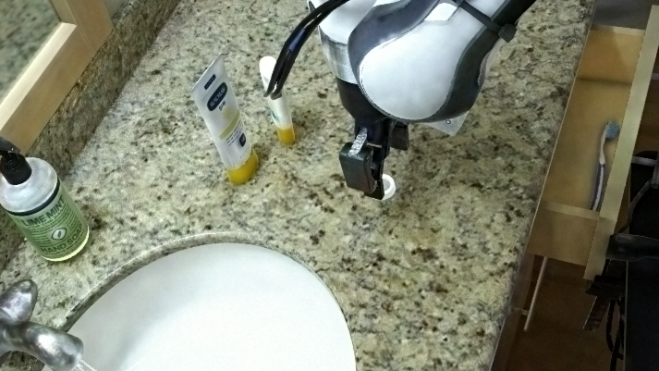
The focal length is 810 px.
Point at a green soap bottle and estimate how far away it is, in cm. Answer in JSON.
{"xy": [58, 240], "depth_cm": 90.6}
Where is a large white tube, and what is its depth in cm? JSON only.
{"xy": [230, 126], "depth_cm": 89.4}
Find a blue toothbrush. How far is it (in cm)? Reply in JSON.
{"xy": [601, 172], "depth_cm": 103.1}
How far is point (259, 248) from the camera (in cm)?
93.5
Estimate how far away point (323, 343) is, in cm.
90.4
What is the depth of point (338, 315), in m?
0.871
